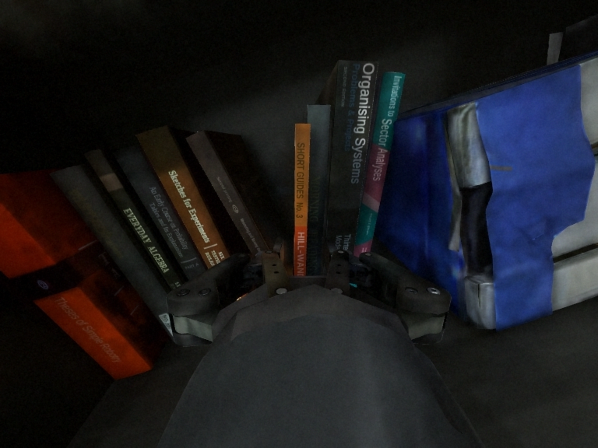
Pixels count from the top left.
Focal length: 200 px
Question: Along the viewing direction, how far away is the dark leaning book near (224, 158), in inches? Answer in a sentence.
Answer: From the lens, the dark leaning book near (224, 158) is about 9.2 inches away.

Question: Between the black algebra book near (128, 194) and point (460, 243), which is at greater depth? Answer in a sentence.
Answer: For the black algebra book near (128, 194) versus point (460, 243), the deeper object is the black algebra book near (128, 194).

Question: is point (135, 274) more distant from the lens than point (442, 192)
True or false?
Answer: true

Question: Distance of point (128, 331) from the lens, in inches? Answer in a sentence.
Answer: Point (128, 331) is at a depth of 9.0 inches.

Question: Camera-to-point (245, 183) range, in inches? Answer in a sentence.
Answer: The depth of point (245, 183) is 10.8 inches.

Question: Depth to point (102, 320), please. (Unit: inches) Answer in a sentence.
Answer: Point (102, 320) appears at a camera distance of 8.3 inches.

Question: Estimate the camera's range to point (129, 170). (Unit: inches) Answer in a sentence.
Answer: The camera sees point (129, 170) at a depth of 8.0 inches.

